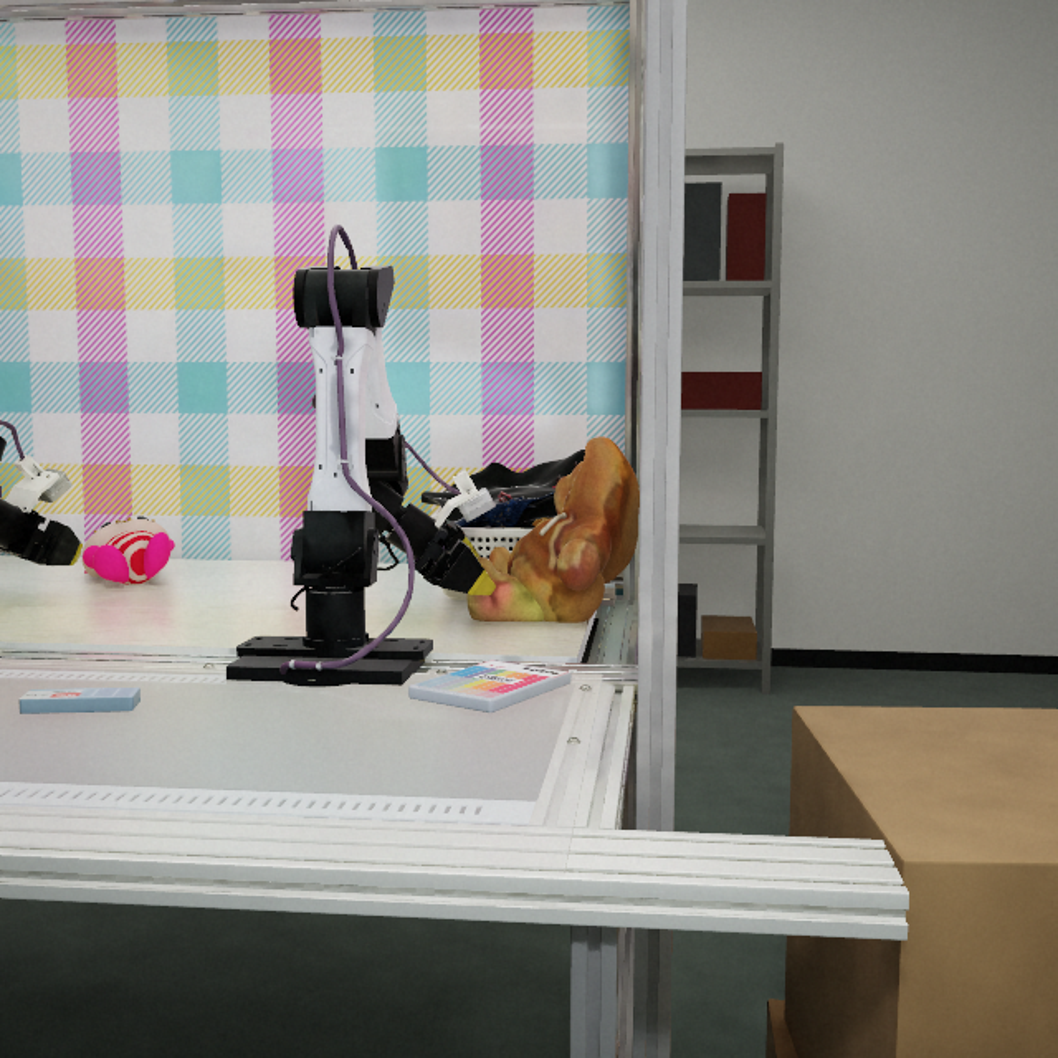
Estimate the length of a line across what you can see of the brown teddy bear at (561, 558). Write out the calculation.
Real span ≈ 24.8 cm
Edge pixels: (503, 621), (636, 479)
Apparent span = sqrt((636 - 503)^2 + (621 - 479)^2) = 195 px
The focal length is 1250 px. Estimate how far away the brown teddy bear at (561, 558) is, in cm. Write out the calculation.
Distance from the camera = focal length * real span / apparent span = 1250 * 24.8 / 195 = 159.0 cm
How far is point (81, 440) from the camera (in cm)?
216.2
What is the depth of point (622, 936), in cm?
201.9
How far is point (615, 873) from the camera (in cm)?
78.2
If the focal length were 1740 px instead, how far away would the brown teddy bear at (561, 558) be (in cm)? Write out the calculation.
Distance from the camera = focal length * real span / apparent span = 1740 * 24.8 / 195 = 221.3 cm
